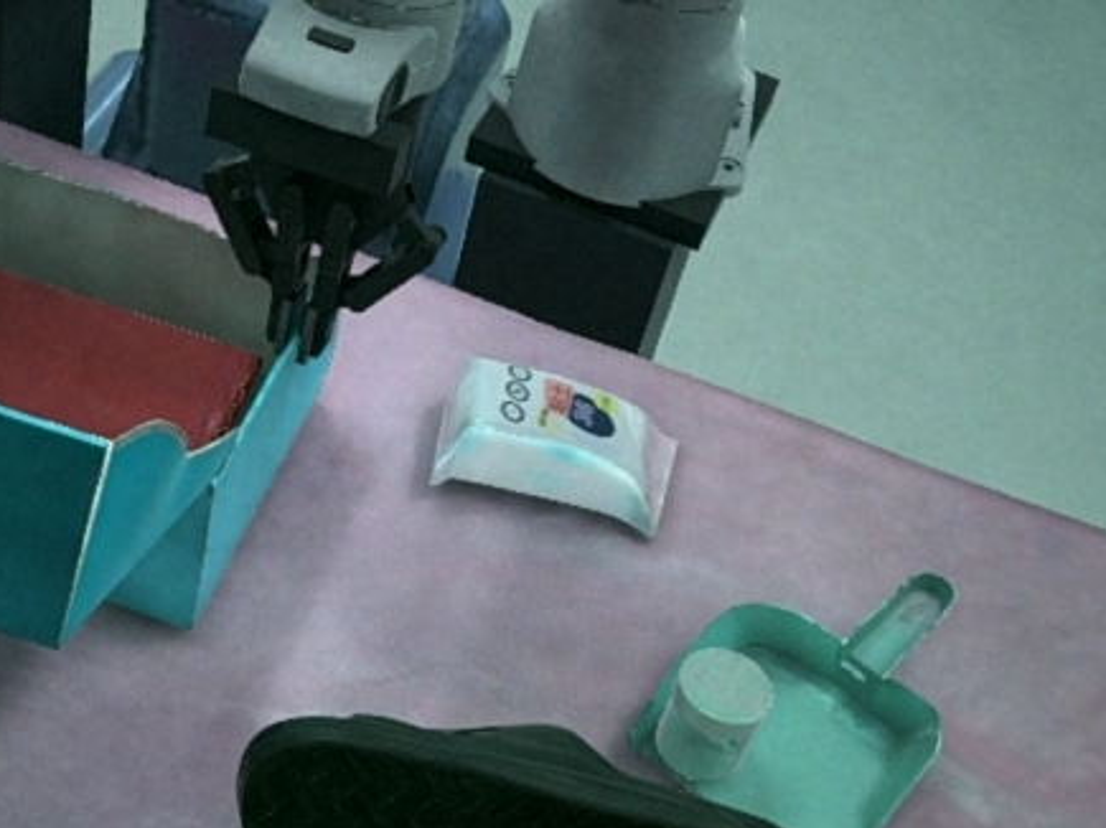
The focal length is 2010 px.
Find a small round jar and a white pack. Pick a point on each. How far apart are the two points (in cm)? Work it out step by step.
Small round jar: at (680, 750), depth ≈ 101.4 cm
White pack: at (553, 433), depth ≈ 112.2 cm
Gap across the image ≈ 17.6 cm
Depth gap = 112.2 - 101.4 = 10.8 cm
Straight-line distance = sqrt(gap across the image^2 + depth gap^2) = sqrt(17.6^2 + 10.8^2) = 20.6 cm
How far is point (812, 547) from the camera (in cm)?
116.4
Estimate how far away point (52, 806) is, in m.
0.950
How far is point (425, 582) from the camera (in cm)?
109.2
